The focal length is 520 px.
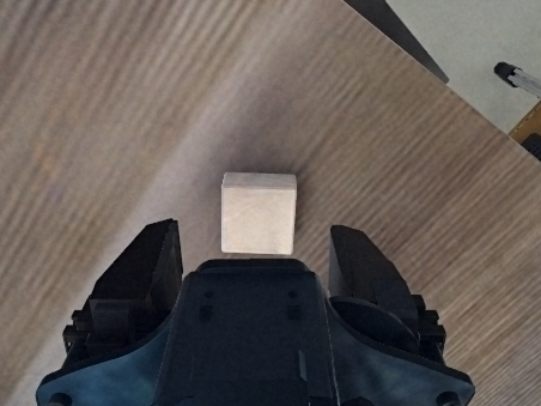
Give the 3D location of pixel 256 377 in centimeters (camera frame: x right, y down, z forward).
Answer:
(-0.2, 2.7, 8.1)

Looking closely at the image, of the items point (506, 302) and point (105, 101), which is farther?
point (506, 302)

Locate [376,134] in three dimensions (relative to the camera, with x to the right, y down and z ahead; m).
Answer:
(0.042, -0.027, 0.206)

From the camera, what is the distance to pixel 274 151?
209 mm

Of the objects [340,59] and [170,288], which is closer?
[170,288]

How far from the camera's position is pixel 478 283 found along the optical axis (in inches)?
9.31

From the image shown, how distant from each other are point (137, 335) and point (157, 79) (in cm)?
10.2

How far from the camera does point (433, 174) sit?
0.700 feet

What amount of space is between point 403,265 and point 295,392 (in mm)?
165

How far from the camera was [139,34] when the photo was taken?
19.0 centimetres

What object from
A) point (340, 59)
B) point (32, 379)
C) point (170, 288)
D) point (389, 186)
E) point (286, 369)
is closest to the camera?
point (286, 369)

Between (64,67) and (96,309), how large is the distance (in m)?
0.107

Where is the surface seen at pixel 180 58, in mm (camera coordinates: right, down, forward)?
(-34, -54, 193)

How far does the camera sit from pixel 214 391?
78mm

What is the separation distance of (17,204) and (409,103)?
0.168m

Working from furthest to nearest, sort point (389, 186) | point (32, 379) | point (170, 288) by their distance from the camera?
point (32, 379) → point (389, 186) → point (170, 288)

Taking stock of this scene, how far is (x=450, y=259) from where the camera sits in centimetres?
23.1

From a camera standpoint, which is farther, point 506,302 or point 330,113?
point 506,302

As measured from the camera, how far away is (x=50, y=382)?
0.120 metres

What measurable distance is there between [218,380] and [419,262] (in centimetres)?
16.9

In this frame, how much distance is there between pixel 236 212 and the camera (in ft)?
0.669

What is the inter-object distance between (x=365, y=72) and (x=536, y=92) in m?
0.657

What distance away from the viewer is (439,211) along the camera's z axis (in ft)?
0.724
